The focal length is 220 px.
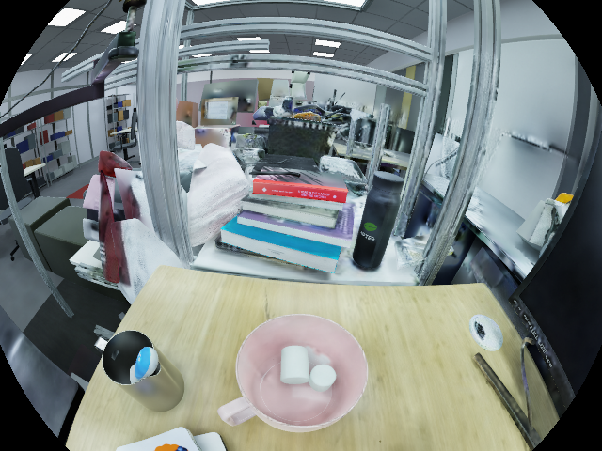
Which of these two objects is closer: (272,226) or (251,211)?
(272,226)

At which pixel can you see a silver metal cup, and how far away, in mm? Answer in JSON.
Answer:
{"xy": [167, 393], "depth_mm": 165}

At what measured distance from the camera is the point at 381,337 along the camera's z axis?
0.302m

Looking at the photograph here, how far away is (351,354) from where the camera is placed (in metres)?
0.215

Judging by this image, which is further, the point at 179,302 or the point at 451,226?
the point at 451,226

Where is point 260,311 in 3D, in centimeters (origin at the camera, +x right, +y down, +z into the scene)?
(-6.5, 13.7, 33.3)

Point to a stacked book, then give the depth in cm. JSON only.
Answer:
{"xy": [295, 201], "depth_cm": 54.2}

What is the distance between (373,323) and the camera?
326mm

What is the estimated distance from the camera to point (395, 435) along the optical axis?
0.165m

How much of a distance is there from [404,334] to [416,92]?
1.869ft

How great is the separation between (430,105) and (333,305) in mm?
557

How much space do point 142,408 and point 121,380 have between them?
0.152 ft

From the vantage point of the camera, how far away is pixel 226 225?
0.515 m

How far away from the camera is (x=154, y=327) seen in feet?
0.878

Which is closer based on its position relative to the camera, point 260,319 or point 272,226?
point 260,319

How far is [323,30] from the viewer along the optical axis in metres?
0.394

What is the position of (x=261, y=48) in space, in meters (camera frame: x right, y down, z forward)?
(-0.166, -0.753, 0.728)

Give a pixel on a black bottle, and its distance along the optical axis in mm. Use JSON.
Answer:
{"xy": [371, 254], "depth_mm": 501}

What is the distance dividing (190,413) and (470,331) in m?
0.464

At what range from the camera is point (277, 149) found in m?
1.088
